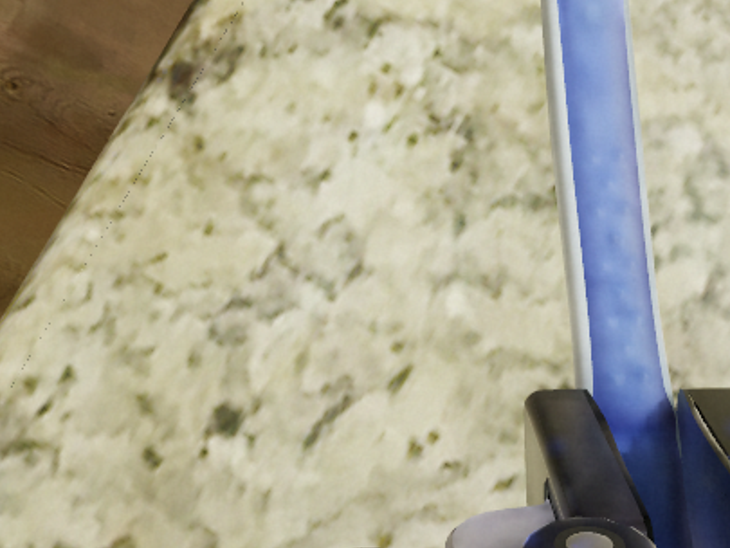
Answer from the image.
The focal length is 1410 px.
### Depth to the point at column 35, row 8, please. Round it.
In camera coordinates, the point at column 35, row 8 has a depth of 116cm.

### Along the viewing direction, how far away is the point at column 186, row 502? Round it.
The estimated depth of the point at column 186, row 502 from the camera is 30cm.

### what is distance of the point at column 449, row 511 to the camera
Round it.
The point at column 449, row 511 appears at a camera distance of 30cm.

### Where along the depth axis is the point at column 208, row 419, counting from the camera? Round it.
The point at column 208, row 419 sits 30cm from the camera.

### Next, the distance between the point at column 35, row 8 and the point at column 193, row 478. Round it.
The real-world distance between the point at column 35, row 8 and the point at column 193, row 478 is approximately 93cm.

